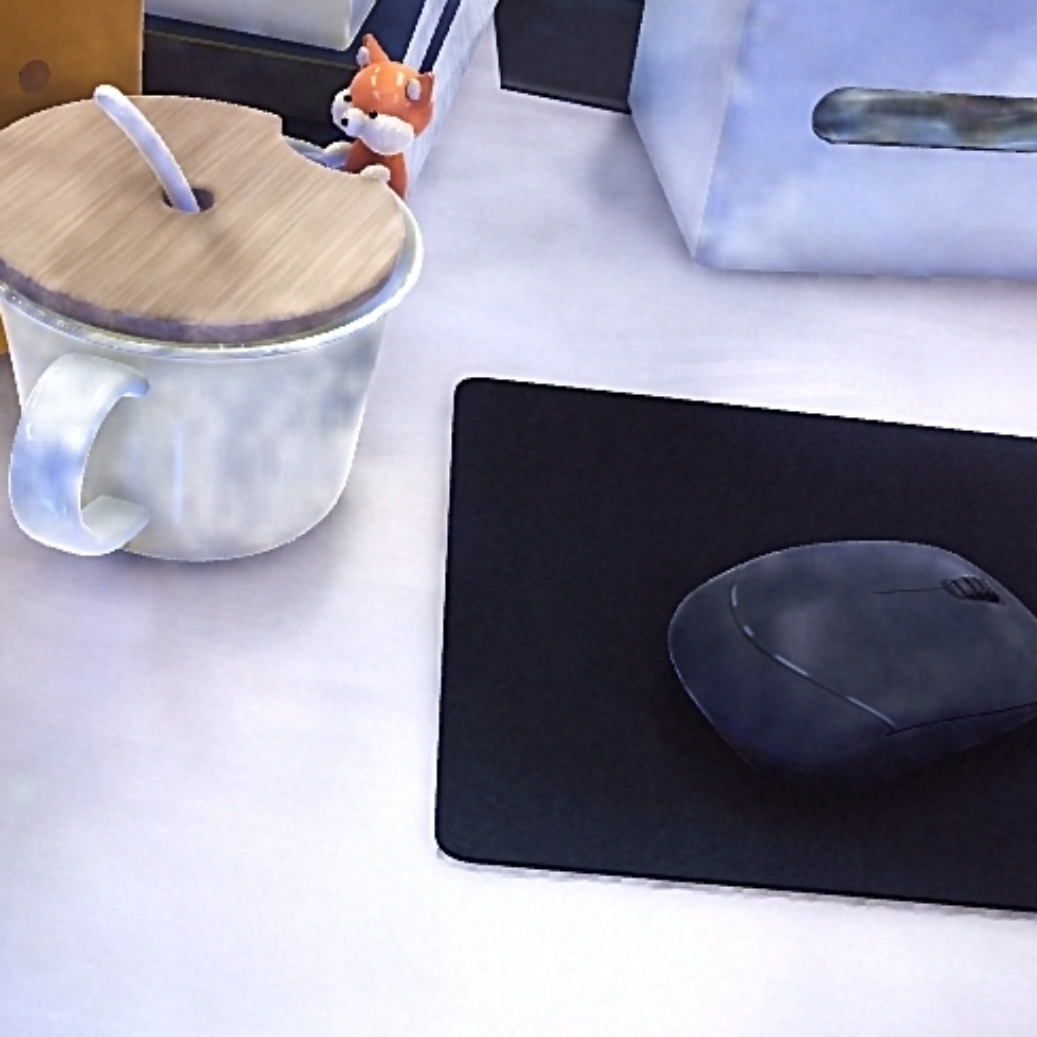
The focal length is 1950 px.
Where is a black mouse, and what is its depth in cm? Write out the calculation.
Location: (777, 677)
Edge pixels: (820, 543), (911, 769)
Size in the image = √((911 - 820)² + (769 - 543)²) = 244 px
Actual size ≈ 5.7 cm
Distance from the camera = focal length · actual size / size in the image = 1950 · 5.7 / 244 = 45.6 cm
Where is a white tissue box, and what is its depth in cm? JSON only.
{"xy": [993, 143], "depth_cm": 60.7}
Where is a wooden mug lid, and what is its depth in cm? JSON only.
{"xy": [155, 276], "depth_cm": 42.8}
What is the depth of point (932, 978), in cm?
40.2
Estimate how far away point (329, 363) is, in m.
0.44
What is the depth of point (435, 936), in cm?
39.4
